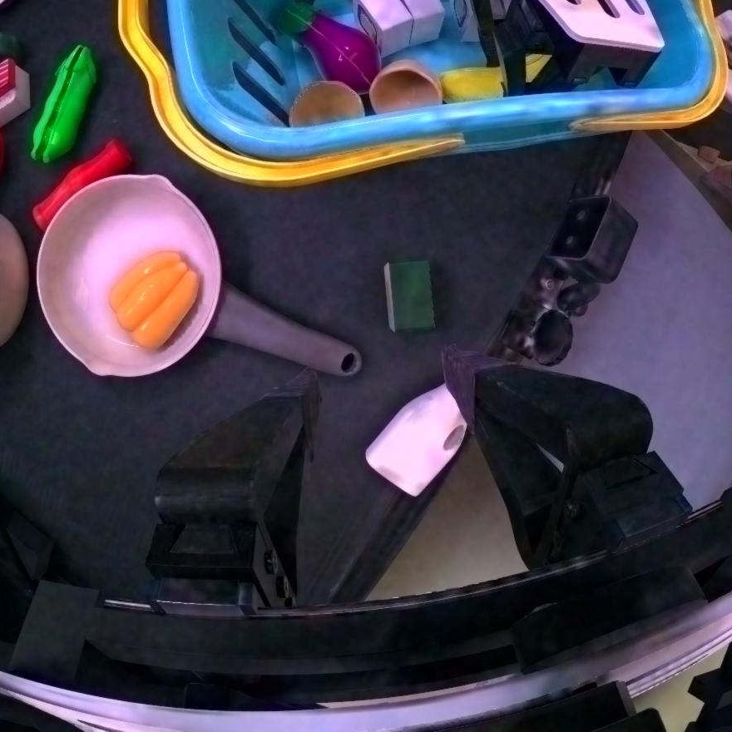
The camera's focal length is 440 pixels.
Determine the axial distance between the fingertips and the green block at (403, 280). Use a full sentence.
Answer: Along where the gripper points, the separation between its tips and the green block at (403, 280) is 8 centimetres.
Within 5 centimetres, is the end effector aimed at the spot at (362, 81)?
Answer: No.
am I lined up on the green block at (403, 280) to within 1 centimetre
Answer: No.
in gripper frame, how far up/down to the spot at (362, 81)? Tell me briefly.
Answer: It's 10 centimetres up.
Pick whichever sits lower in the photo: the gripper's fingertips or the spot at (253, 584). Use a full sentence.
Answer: The spot at (253, 584) is lower in the photo.
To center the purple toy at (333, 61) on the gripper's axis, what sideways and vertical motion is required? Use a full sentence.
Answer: Pointing the fingers straight at the purple toy at (333, 61) calls for a shift of 1 centimetre left and 11 centimetres up.
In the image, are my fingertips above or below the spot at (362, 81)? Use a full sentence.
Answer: The fingertips appear below the spot at (362, 81) in the image.
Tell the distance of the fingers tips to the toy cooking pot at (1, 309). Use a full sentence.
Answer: The straight-line distance between the gripper tips and the toy cooking pot at (1, 309) is 26 centimetres.
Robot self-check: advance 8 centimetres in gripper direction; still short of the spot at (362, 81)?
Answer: Yes.
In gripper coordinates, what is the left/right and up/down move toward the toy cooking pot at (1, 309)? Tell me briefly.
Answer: Move the gripper 24 centimetres left and 2 centimetres down.
